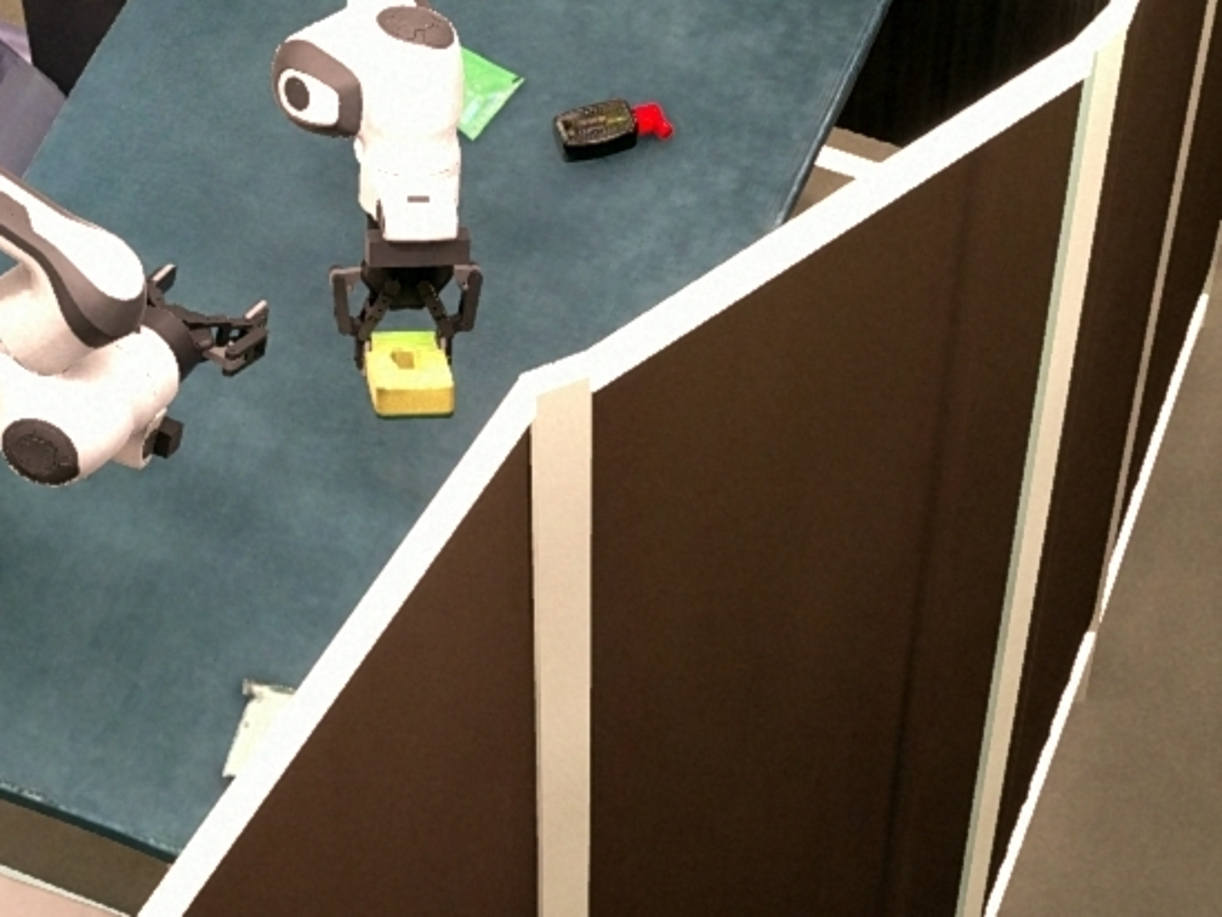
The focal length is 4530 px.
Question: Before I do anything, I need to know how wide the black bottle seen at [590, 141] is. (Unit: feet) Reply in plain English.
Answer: About 0.2 ft, judging by the image.

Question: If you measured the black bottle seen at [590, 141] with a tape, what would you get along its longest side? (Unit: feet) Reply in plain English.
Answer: It comes to about 0.3 ft.

